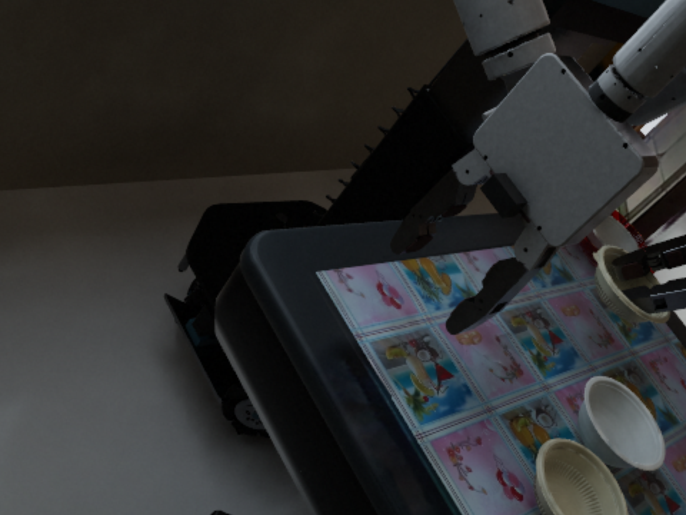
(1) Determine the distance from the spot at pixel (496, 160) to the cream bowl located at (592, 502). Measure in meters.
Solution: 0.49
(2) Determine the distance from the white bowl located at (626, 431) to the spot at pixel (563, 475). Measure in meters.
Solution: 0.18
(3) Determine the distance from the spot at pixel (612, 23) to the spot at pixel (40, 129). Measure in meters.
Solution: 1.14
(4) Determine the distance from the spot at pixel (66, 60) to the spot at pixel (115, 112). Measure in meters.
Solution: 0.21
